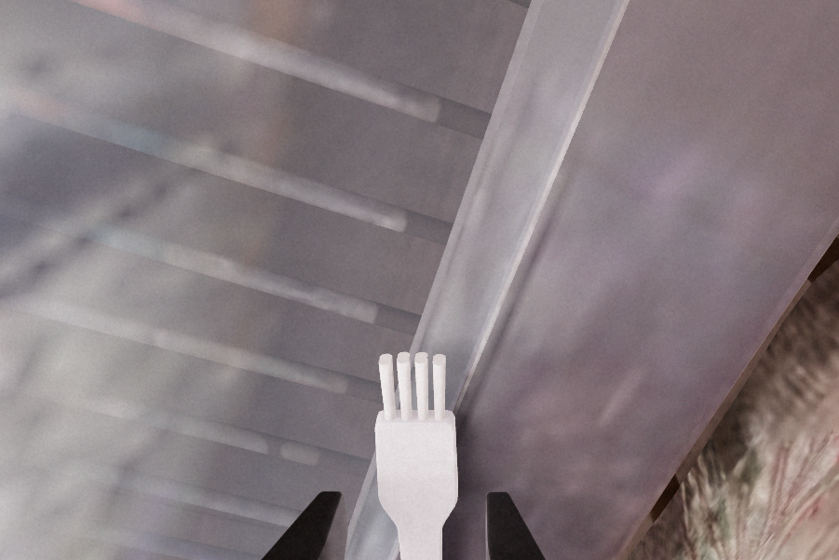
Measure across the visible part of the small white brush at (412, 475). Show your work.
Physical size ≈ 1.5 cm
Endpoints: (377, 477), (457, 473)
Size in pixels = sqrt((457 - 377)^2 + (477 - 473)^2) = 80 px
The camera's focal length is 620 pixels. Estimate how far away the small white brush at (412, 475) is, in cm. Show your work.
Depth = focal length * physical size / size in pixels = 620 * 1.5 / 80 = 11.6 cm
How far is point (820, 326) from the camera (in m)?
0.233
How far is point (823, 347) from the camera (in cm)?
22.9
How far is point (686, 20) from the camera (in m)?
0.083
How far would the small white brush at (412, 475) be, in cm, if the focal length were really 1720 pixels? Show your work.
Depth = focal length * physical size / size in pixels = 1720 * 1.5 / 80 = 32.2 cm
